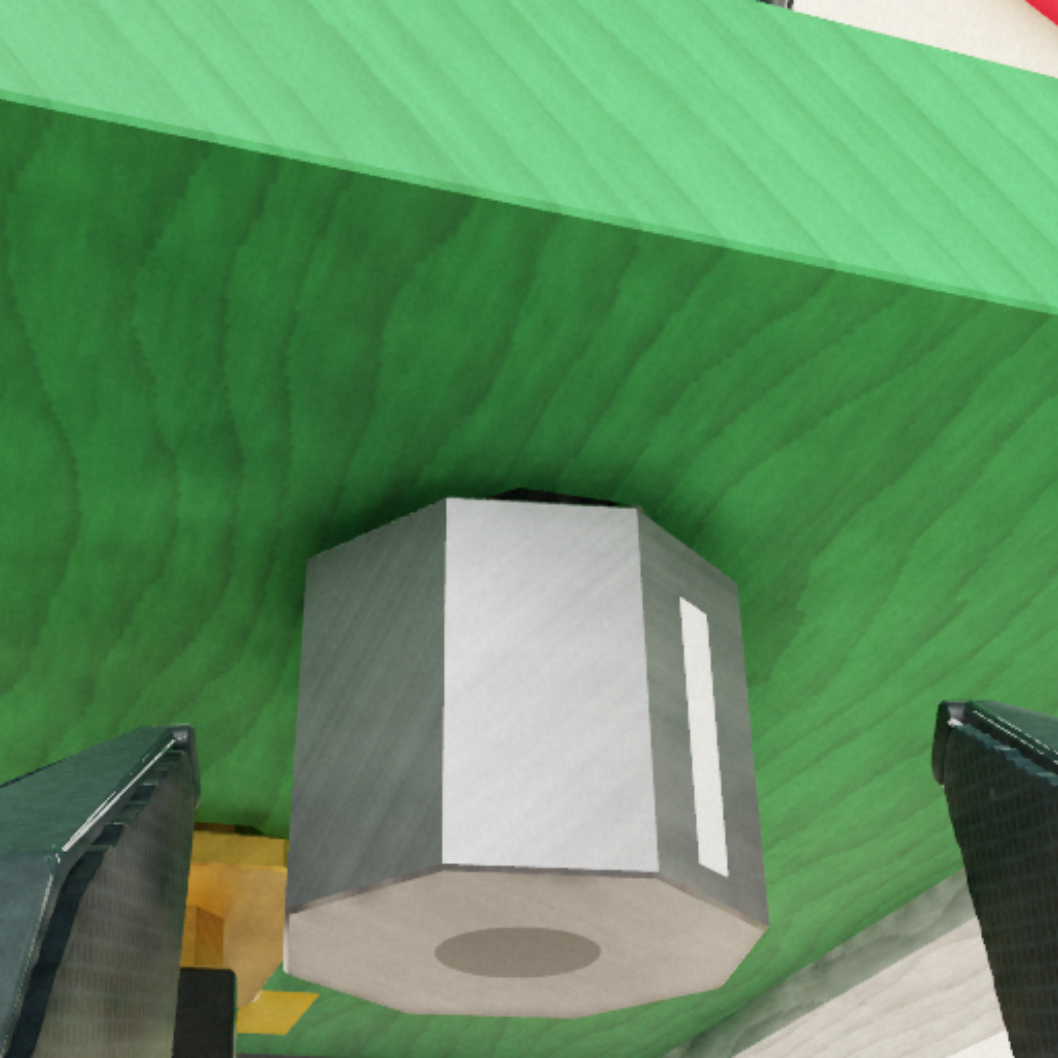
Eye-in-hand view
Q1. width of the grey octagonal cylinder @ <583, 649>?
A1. 2.8cm, roughly.

